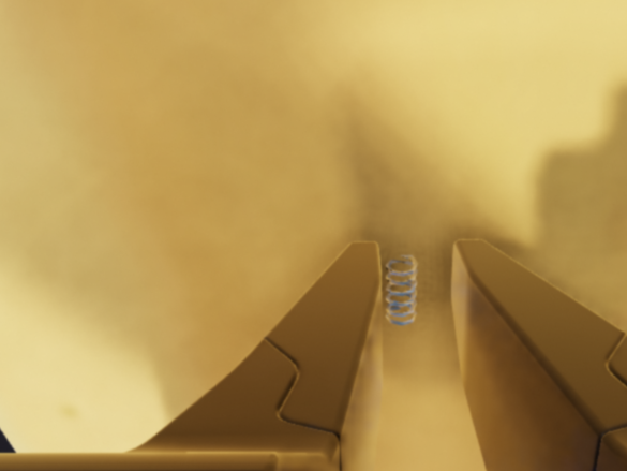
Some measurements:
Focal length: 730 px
The camera sees point 11,303 at a depth of 5.0 inches.
The distance between the camera and the coil spring at 389,311 comes out to 4.7 inches.
Measured from the camera, point 28,91 is 4.1 inches away.
The distance separating the coil spring at 389,311 and point 28,91 is roughly 2.5 inches.
From the look of it, point 308,293 is 3.5 inches from the camera.
In this image, the depth of point 299,82 is roughly 4.0 inches.
The camera depth at point 75,246 is 4.7 inches.
The direct distance between point 11,303 and point 100,29 works out to 2.1 inches.
